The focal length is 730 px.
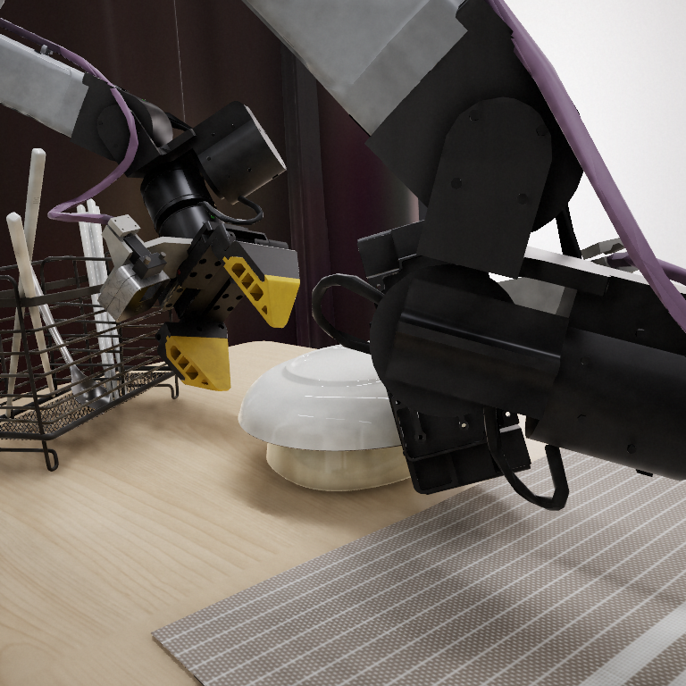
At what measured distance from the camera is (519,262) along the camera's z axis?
0.797 ft

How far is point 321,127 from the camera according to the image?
184.9 centimetres

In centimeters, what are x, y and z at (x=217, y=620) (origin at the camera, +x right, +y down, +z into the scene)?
(-5.7, 12.6, 33.3)

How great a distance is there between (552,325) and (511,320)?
15mm

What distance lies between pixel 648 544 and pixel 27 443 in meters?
0.48

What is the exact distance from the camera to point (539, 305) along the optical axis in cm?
36.2

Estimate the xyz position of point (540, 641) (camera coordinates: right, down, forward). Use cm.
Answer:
(8.2, 12.4, 30.2)

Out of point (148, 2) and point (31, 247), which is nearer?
point (31, 247)

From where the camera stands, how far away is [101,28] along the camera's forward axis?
1.54 metres

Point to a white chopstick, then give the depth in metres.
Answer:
[14,224], 0.440 metres

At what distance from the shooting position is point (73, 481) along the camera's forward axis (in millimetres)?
520

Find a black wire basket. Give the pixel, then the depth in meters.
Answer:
(12, 434), 0.538 meters

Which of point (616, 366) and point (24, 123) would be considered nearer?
point (616, 366)

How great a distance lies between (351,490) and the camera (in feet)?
1.55

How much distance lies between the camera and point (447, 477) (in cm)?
38.7

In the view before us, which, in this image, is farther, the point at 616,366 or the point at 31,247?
the point at 31,247

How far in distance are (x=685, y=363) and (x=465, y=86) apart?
0.12 m

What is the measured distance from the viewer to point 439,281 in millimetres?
272

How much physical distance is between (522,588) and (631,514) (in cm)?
10.3
